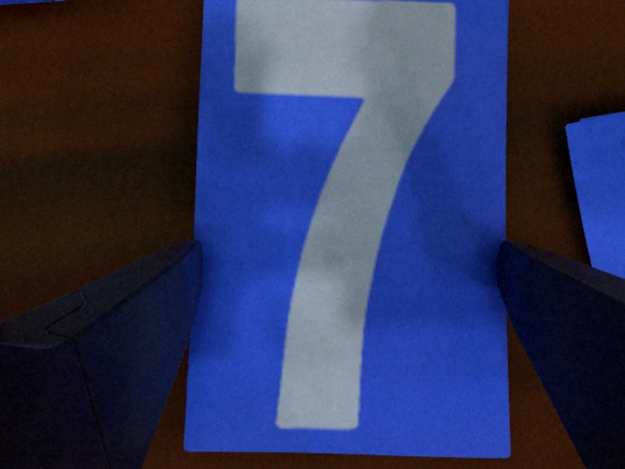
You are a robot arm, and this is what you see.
Input: Say how much deeper the surface at [518, 228] sits than the surface at [288, 293].
Output: about 2.0 inches
Input: So how far away from us is the surface at [154, 80] in this picture?
Output: about 6.5 inches
Input: how far away is the surface at [553, 150] from the camera in this shot
Output: about 6.4 inches
Input: What's the distance from my viewpoint to the surface at [522, 300]?
Output: about 3.8 inches
Input: What's the camera depth reading for the surface at [257, 292]?
Output: about 4.3 inches
Input: Are the camera and the surface at [30, 85] separated by more than 10 inches? Write 1 for yes and 0 for no.
Output: 0
Input: Could you work out the distance between the surface at [518, 228] and the surface at [30, 85]?
Output: about 7.3 inches
